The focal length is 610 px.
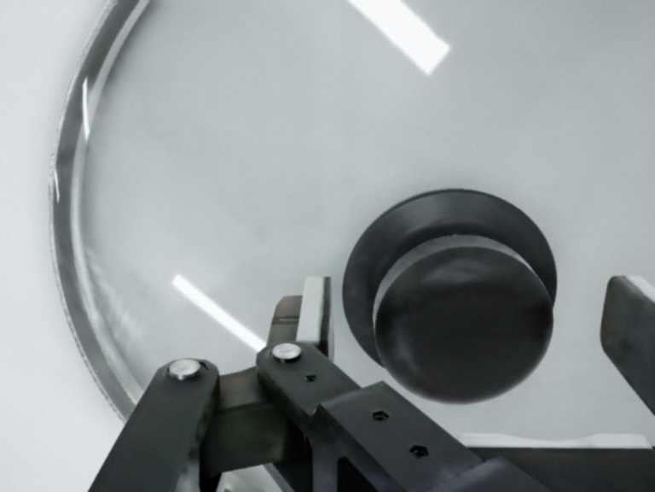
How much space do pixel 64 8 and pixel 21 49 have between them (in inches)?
0.74

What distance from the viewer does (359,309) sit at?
0.173m

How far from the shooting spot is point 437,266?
0.144 metres

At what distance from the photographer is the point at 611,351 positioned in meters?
0.155

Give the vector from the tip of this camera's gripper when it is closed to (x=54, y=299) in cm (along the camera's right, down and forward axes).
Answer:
(-13.2, 0.5, 4.5)

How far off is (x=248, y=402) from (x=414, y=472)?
1.57 inches

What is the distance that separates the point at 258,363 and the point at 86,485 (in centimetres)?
16.9

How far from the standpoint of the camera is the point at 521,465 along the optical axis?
0.089m

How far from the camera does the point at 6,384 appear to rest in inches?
8.90

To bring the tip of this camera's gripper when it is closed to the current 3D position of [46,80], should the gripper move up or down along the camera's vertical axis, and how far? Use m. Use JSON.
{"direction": "up", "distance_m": 0.065}

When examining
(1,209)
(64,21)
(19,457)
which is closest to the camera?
(64,21)

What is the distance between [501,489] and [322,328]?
6.1 cm

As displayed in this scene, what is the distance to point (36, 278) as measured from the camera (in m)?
0.211

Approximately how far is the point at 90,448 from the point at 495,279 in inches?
6.88

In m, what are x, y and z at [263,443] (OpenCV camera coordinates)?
(-0.012, 0.037, 0.113)

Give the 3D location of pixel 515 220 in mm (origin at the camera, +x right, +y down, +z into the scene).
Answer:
(51, -7, 164)

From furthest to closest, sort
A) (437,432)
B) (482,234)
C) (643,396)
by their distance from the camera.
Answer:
(482,234) > (643,396) > (437,432)

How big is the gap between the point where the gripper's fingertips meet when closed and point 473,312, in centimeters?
2.4

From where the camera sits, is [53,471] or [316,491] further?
[53,471]

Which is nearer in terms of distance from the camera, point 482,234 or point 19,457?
point 482,234

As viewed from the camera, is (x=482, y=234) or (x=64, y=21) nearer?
(x=482, y=234)

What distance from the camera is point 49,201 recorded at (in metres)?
0.186

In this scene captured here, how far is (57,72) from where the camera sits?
187mm

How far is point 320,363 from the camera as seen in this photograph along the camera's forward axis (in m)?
0.113

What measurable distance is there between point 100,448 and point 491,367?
16.1 cm

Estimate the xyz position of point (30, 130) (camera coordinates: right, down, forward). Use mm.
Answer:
(-94, -37, 193)

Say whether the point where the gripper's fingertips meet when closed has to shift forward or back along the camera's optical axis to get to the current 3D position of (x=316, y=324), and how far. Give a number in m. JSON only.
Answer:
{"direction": "back", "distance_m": 0.038}
